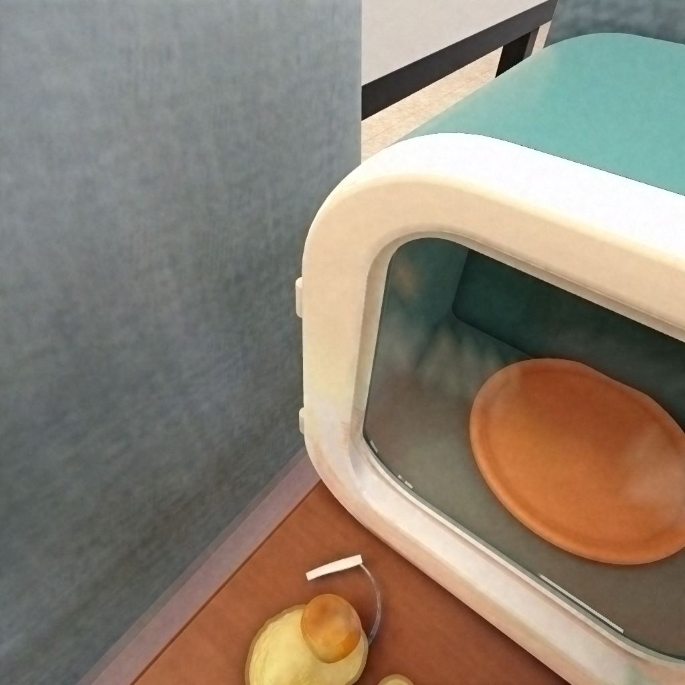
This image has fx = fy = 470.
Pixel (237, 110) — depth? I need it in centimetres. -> 14.5 centimetres.
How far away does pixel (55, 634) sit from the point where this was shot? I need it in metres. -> It's roughly 0.171 metres from the lens.
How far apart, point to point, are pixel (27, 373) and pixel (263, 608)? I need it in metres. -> 0.107 metres or so.
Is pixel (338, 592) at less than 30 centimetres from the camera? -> Yes.
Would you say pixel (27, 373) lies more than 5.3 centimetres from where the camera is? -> Yes.
